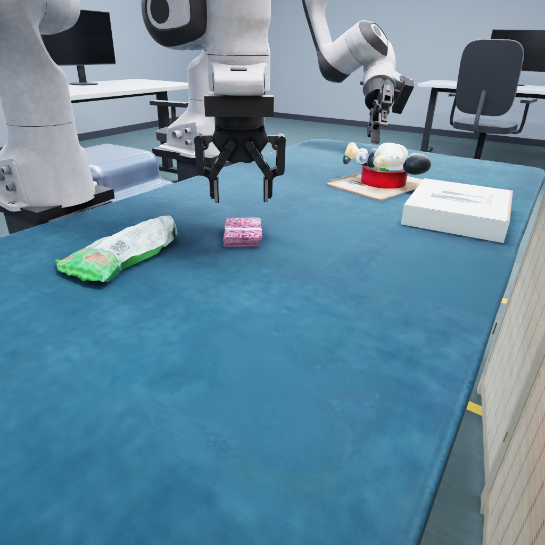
distance camera pixel (411, 477) Answer: 326 millimetres.
What's the length of the vector from the white cardboard box @ (481, 222) to the brown spiral notebook @ (348, 182)? Answer: 354 millimetres.
quick check: the white cardboard box @ (481, 222) or the brown spiral notebook @ (348, 182) closer to cam? Answer: The white cardboard box.
Find the depth of pixel (93, 374). Answer: 418 millimetres.
Okay, how far behind pixel (237, 301) does pixel (511, 332) sit? Answer: 653 millimetres.
